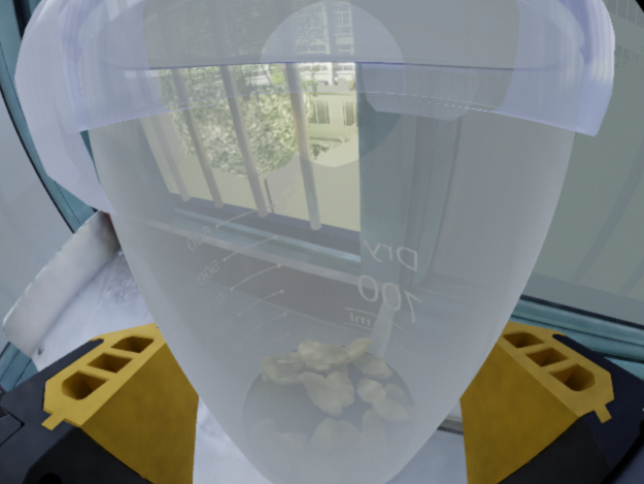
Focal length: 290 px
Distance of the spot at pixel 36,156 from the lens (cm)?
Relative to the camera, the spot at pixel 36,156 sits at a depth of 30.1cm.
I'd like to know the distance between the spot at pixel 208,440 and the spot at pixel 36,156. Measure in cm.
The vector from the spot at pixel 208,440 to the spot at pixel 36,156 has a length of 50.2cm.
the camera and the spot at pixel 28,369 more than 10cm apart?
yes
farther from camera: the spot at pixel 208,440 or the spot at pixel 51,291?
Between the spot at pixel 208,440 and the spot at pixel 51,291, the greater distance from the camera belongs to the spot at pixel 51,291.
